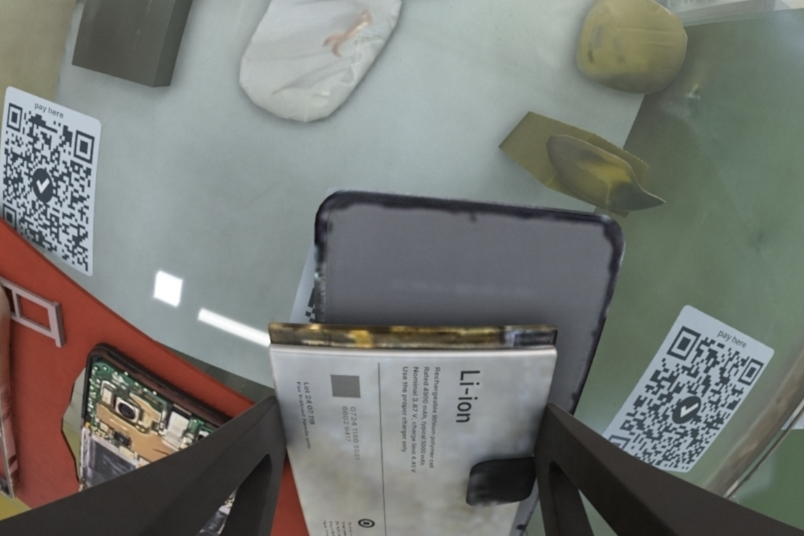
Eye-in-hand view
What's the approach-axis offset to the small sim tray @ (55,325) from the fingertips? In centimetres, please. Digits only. 1
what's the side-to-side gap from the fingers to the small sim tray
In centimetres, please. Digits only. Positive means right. -11
